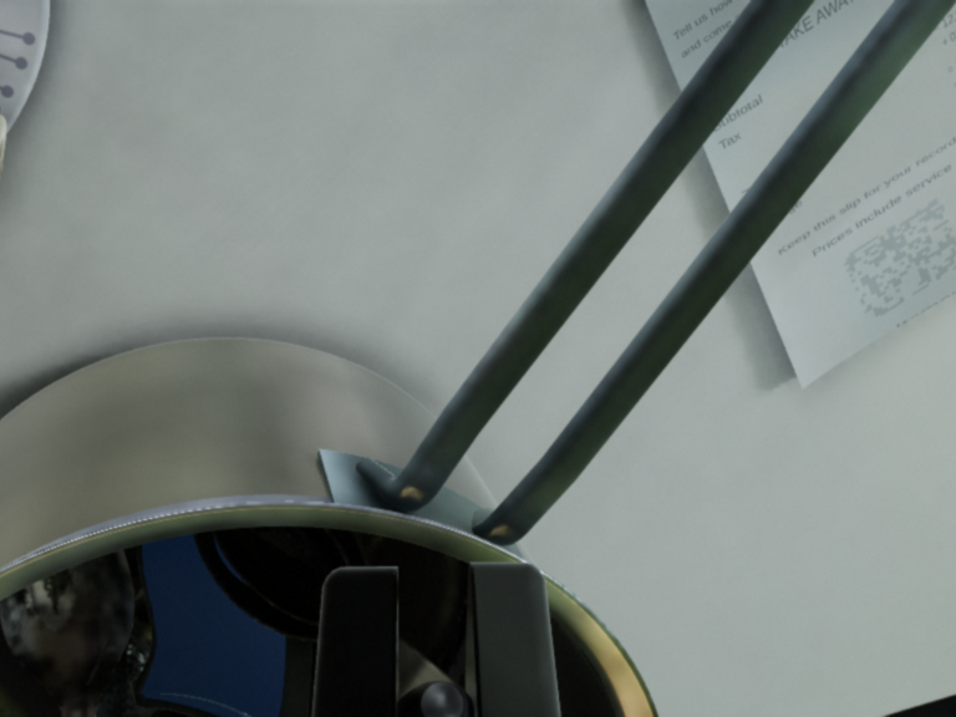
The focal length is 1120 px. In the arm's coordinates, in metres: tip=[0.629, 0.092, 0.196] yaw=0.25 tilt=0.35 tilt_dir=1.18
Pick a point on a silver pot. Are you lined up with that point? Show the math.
Silver pot: at (39, 474)
Where the gripper would land: (260, 168)
Error right in the picture ≈ -0.051 m
Error up in the picture ≈ -0.044 m
Picture right, in the arm's axes = (cos(yaw), sin(yaw)) = (cos(0.25), sin(0.25)) = (0.969, 0.247)
Picture up, in the arm's axes = (-sin(yaw), cos(yaw)) = (-0.247, 0.969)
Move = error right × picture right + error up × picture up = -0.051 × (0.969, 0.247) + (-0.044) × (-0.247, 0.969) = (-0.039, -0.055) m
Target = tip + move = (0.629, 0.092) + (-0.039, -0.055) = (0.590, 0.037) m
Distance to move = √((-0.039)² + (-0.055)²) = 0.067 m
Lined up (within 0.02 m)? 0.067 ≥ 0.02, so no
